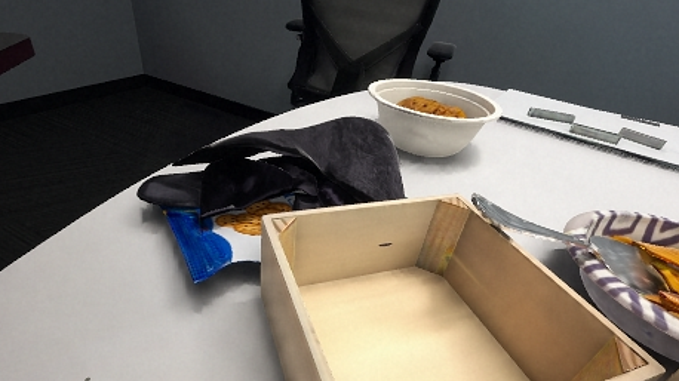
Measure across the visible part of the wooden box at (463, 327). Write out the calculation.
Physical size ≈ 14.2 cm
Opposite edges: (284, 378), (579, 295)
Size in the image = √((579 − 284)² + (378 − 295)²) = 306 px
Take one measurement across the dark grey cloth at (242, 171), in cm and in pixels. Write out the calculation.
Physical size ≈ 19.5 cm
Opposite edges: (141, 183), (397, 155)
Size in the image = √((397 − 141)² + (183 − 155)²) = 258 px
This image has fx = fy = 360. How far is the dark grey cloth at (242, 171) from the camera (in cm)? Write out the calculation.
Distance from the camera = focal length × physical size / size in the image = 360 × 19.5 / 258 = 27.2 cm
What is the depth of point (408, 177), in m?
0.380
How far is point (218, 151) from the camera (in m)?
0.283
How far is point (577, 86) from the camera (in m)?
1.559
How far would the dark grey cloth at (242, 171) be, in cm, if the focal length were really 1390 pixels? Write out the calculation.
Distance from the camera = focal length × physical size / size in the image = 1390 × 19.5 / 258 = 105.1 cm
